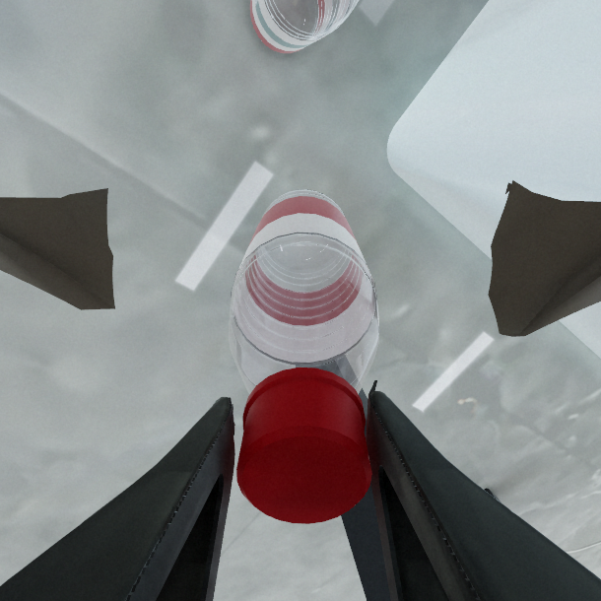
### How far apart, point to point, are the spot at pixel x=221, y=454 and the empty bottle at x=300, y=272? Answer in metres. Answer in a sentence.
The 3D distance between the spot at pixel x=221, y=454 and the empty bottle at x=300, y=272 comes to 0.064 metres.

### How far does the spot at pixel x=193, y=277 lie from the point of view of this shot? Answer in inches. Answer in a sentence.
The spot at pixel x=193, y=277 lies at roughly 18.5 inches from the camera.

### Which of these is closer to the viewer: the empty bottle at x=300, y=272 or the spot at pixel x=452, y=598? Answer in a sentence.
Between the empty bottle at x=300, y=272 and the spot at pixel x=452, y=598, the one closer to the camera is the spot at pixel x=452, y=598.

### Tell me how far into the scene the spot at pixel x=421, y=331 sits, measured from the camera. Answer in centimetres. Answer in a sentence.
The spot at pixel x=421, y=331 appears at a camera distance of 58.4 centimetres.

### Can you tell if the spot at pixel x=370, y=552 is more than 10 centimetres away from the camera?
yes

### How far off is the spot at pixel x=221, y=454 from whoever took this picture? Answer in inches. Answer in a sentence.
The distance from the camera to the spot at pixel x=221, y=454 is 3.4 inches.

